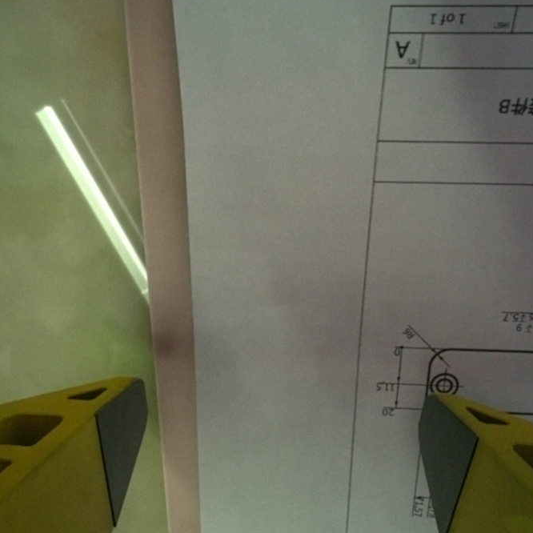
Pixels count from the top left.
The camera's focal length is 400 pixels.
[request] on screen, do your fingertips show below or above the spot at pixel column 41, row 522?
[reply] Above
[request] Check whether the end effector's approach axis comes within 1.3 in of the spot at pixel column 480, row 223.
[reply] No
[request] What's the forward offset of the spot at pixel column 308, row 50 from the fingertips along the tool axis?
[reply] 1.9 cm
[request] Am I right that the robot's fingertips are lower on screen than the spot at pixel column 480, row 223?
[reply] Yes
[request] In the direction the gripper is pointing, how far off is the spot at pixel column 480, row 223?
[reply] 1.6 cm
